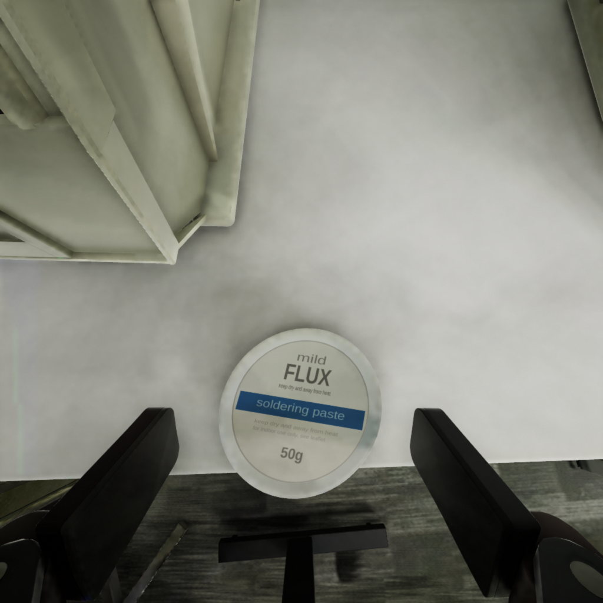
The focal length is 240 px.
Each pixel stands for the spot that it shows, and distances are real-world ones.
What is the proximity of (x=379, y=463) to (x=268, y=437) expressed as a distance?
0.191ft

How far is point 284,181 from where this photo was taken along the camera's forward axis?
0.481 feet

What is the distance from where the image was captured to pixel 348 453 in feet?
0.271

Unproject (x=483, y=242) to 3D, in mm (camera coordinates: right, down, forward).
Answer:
(102, -33, 136)

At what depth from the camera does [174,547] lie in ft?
3.146

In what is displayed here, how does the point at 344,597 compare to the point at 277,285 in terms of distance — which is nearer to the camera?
the point at 277,285

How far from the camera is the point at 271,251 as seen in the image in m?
0.135

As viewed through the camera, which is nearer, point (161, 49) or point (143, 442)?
point (143, 442)

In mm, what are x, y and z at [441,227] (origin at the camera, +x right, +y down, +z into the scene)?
(80, -42, 139)

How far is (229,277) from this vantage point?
0.131m

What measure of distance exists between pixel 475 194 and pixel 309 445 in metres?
0.163

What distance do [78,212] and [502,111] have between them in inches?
9.42

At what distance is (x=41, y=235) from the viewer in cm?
8.1

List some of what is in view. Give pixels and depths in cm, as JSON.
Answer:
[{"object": "short white cylinder", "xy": [305, 430], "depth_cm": 8.4}]

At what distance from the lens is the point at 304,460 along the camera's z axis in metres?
0.082

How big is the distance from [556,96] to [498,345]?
0.182 m

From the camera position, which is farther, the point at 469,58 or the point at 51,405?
the point at 469,58

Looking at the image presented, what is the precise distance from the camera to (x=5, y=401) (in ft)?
0.377
